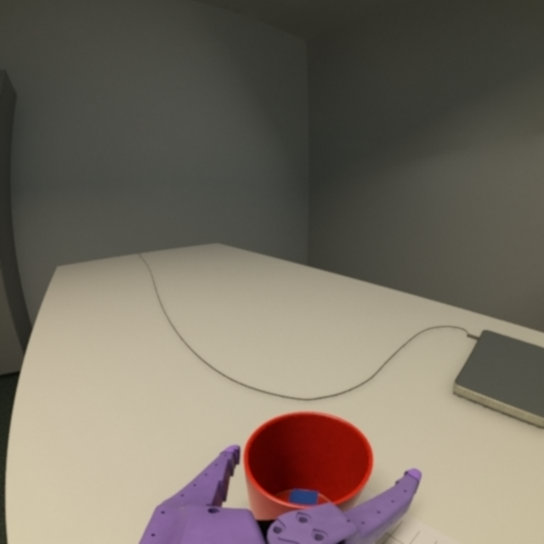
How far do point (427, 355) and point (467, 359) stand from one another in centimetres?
6.7

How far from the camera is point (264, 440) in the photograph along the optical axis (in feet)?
0.47

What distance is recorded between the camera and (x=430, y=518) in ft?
0.42

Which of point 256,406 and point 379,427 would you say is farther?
point 256,406

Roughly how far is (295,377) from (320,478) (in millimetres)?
173

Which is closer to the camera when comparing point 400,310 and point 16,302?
point 400,310

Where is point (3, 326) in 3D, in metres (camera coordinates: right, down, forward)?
(-1.603, 0.328, 1.080)

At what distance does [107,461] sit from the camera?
18.1 centimetres

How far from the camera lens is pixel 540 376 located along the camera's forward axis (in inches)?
9.21

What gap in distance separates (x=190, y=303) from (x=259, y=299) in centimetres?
15.3

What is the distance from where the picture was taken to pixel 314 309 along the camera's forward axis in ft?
1.82

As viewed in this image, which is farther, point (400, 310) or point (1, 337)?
point (1, 337)

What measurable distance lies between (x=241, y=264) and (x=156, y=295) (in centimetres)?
36.2

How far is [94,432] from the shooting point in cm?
21.3

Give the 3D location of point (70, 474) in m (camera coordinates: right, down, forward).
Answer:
(-0.182, 0.182, 0.154)

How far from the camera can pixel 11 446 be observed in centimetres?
15.4

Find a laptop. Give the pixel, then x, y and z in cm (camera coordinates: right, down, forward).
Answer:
(508, 370), at (32.8, 13.6, 26.8)

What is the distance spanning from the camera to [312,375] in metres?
0.34
